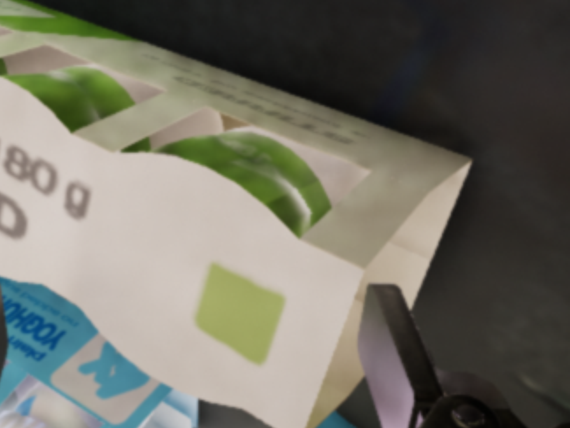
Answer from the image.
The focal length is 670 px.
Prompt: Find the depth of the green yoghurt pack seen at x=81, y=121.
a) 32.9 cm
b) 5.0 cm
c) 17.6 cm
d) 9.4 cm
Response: c

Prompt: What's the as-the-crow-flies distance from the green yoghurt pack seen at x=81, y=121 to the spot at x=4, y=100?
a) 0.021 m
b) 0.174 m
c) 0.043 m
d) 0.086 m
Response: a

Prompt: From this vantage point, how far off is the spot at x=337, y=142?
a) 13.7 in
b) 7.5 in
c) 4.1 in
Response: b

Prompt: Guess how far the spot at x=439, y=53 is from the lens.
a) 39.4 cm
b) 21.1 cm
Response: b

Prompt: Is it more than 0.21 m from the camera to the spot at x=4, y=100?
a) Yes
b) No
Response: b

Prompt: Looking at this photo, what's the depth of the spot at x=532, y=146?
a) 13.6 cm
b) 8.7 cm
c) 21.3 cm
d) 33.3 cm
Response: c

